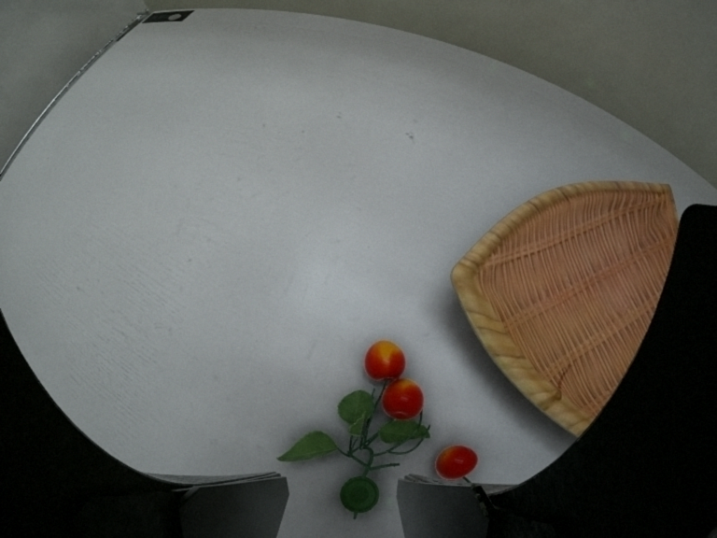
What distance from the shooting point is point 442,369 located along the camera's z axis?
200 mm

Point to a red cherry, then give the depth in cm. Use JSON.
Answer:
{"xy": [452, 464], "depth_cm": 16.0}

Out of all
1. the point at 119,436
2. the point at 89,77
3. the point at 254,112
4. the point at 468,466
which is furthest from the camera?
the point at 89,77

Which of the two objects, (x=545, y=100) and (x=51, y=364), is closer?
(x=51, y=364)

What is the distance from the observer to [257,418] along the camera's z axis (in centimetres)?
19.0

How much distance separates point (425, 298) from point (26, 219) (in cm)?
42.3

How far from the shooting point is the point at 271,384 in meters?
0.198

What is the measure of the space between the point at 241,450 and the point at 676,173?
19.50 inches

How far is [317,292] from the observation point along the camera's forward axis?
0.717 feet

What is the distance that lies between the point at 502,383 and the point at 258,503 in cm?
17.1

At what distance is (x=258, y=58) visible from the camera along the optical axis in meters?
0.310

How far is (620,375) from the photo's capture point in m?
0.176

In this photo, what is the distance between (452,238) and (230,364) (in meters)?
0.171

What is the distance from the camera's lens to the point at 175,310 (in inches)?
8.46

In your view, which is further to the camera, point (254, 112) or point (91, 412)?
point (254, 112)

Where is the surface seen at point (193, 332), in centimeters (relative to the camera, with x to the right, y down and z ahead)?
(-11.1, 4.3, 21.0)

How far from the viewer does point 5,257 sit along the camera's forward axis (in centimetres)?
23.5

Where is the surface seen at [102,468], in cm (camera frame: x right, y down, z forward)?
(-3.0, 2.4, 2.7)
